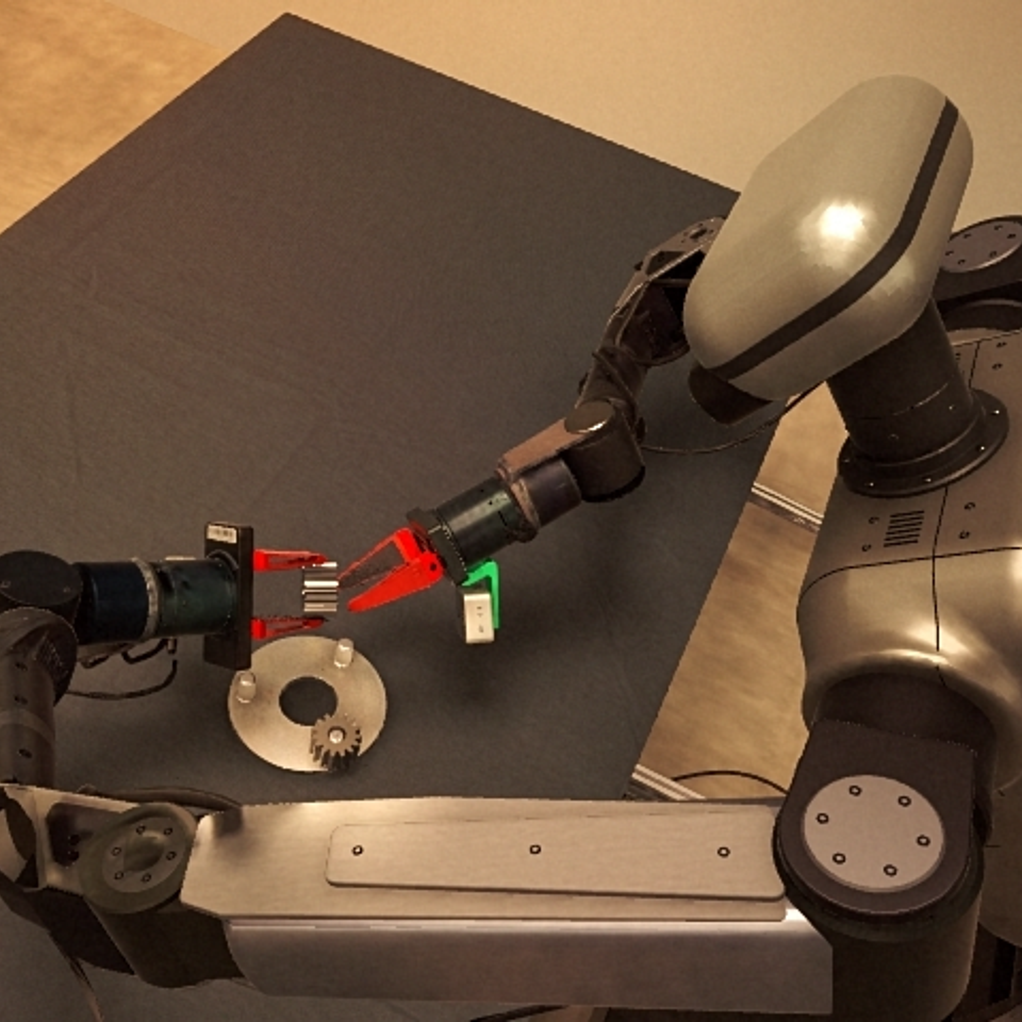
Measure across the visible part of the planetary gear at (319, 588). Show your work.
Actual size ≈ 4.1 cm
Opposite edges: (319, 564), (319, 616)
Apparent size = 616 - 564 = 52 px
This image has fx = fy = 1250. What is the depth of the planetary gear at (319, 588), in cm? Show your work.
Distance = focal length × actual size / apparent size = 1250 × 4.1 / 52 = 98.6 cm
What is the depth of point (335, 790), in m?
1.053
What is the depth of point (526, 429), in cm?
137.3
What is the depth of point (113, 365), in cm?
133.2
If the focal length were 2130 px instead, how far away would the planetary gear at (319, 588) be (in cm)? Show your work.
Distance = focal length × actual size / apparent size = 2130 × 4.1 / 52 = 167.9 cm
